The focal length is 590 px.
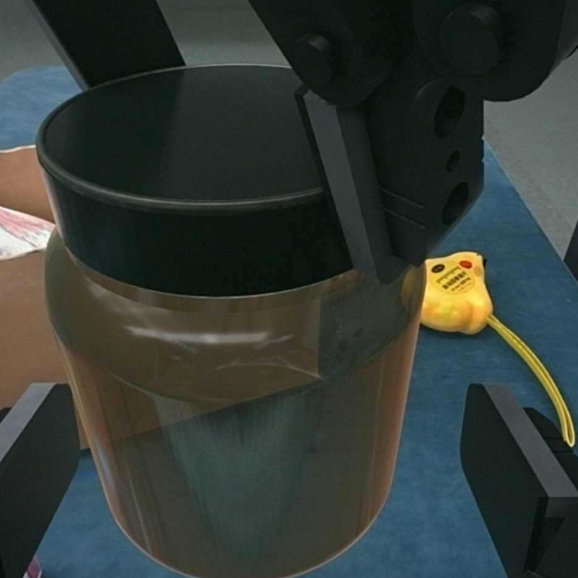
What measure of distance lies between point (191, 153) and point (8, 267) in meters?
0.22

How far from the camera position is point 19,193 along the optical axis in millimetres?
391

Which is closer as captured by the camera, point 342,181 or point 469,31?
point 469,31

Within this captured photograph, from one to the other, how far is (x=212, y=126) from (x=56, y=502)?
8.0 cm

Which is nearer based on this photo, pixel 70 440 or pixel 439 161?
pixel 439 161

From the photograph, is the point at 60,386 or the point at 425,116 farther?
the point at 60,386

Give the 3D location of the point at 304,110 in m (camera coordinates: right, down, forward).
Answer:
(0.002, -0.021, 0.071)

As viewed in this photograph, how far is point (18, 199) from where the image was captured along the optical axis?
1.288 feet

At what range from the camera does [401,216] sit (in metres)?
0.08

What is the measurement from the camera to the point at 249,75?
127 millimetres

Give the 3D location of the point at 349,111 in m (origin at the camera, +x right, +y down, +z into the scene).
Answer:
(0.007, -0.020, 0.068)

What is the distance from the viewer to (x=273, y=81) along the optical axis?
12.4cm

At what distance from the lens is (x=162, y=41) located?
12.8 cm

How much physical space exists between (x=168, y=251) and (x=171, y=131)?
0.03m

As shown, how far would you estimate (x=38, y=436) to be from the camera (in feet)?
0.36

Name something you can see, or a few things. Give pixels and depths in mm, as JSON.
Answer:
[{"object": "jar", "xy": [191, 420], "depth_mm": 98}, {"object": "yellow tape measure", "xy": [464, 290], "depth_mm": 466}]

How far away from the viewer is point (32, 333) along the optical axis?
307 millimetres

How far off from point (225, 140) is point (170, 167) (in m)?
0.01
